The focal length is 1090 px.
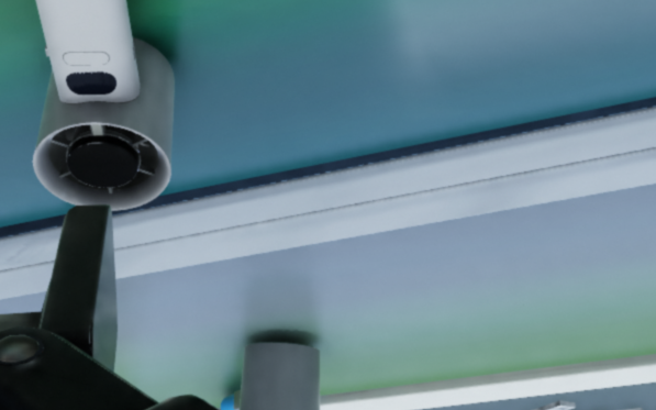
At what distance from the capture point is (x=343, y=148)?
0.555 m

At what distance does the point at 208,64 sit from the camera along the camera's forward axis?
0.485m

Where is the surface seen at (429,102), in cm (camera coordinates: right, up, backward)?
(4.7, 4.8, -51.9)

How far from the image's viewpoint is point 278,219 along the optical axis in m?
0.610

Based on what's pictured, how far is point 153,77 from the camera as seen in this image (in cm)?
45.6

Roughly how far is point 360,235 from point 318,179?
0.292 ft

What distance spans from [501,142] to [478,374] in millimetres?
373

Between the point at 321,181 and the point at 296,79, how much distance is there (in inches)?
3.38

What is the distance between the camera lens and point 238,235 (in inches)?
24.60

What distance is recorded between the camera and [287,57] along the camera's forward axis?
0.483 m

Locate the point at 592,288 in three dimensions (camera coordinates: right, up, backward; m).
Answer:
(0.169, -0.053, -0.728)

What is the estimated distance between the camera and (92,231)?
0.144 metres

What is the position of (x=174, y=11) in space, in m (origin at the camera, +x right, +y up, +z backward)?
(-0.064, 0.081, -0.450)

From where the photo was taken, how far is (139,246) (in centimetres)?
63.5

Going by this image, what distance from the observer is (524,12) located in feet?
1.511
